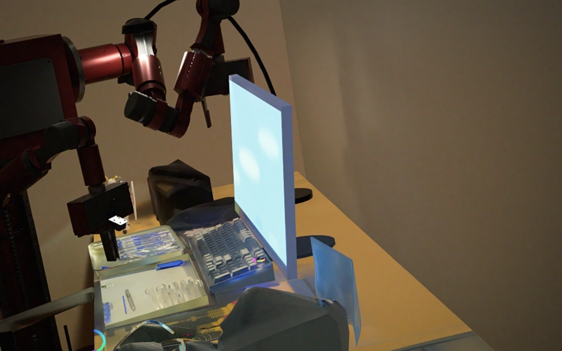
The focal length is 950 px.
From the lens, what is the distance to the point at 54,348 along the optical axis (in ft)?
8.875

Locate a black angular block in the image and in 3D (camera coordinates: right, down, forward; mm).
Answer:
(178, 180), at (-269, 12, 2491)

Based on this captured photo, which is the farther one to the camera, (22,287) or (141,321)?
(22,287)

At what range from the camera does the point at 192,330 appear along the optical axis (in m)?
1.741

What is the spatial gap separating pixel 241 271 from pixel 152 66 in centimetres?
65.2

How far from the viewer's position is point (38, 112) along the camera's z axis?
2.329m

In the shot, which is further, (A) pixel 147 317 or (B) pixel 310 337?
(A) pixel 147 317

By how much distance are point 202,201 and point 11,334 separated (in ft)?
1.907

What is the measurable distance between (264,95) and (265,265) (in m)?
0.348

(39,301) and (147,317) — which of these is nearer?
(147,317)

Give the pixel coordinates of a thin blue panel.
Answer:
[333, 272]

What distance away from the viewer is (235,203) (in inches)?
93.37

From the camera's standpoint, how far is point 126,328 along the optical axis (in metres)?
1.806

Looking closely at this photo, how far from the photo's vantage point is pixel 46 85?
7.659 feet

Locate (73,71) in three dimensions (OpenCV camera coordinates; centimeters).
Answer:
(-52.6, -26.3, 240.9)

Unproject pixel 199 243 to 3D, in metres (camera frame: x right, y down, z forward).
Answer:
(-0.188, 0.157, 2.199)

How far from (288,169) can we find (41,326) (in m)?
1.224

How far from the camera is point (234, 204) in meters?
2.477

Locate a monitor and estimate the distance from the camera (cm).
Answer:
(261,141), 198.1 cm

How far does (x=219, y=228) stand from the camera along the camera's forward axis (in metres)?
2.263
